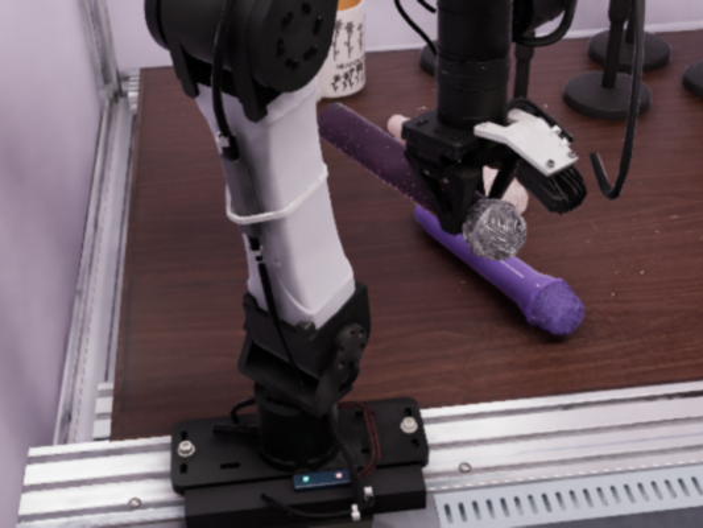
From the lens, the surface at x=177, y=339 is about 95.4 cm away.
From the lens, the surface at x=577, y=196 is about 77.5 cm away.
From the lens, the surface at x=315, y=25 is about 57.1 cm away.
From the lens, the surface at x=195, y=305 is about 99.4 cm away.
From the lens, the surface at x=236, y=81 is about 57.1 cm away.
